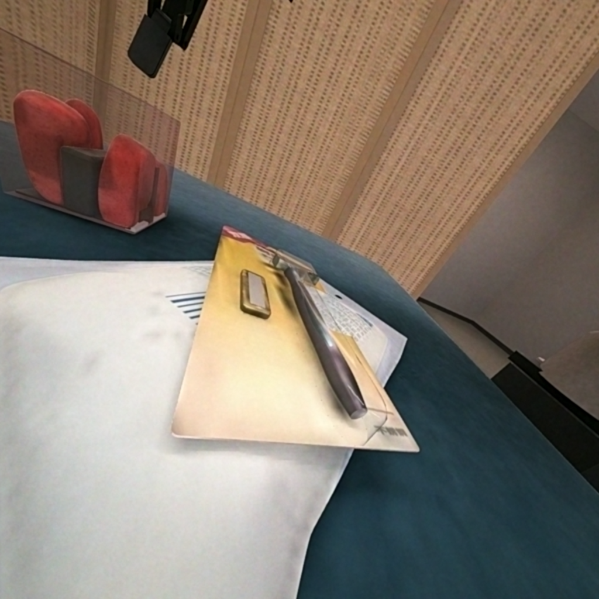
farther target (the yellow razor package seen at (265, 313), the spot at (356, 202)): spot at (356, 202)
the spot at (181, 160) camera range (centimetres): 83.7
distance between the spot at (355, 128) and the yellow razor package seen at (265, 313) (centimetres): 92.2
distance the spot at (237, 144) to the spot at (513, 484) (centimetres): 101.4
the spot at (237, 144) depth estimate (centimetres): 79.5
distance from the spot at (317, 202) to the spot at (234, 79) (centimetres): 46.9
the spot at (355, 128) depth from viewpoint (centimetres): 76.4
the spot at (356, 202) to the spot at (181, 160) straight line (centimetres): 69.9
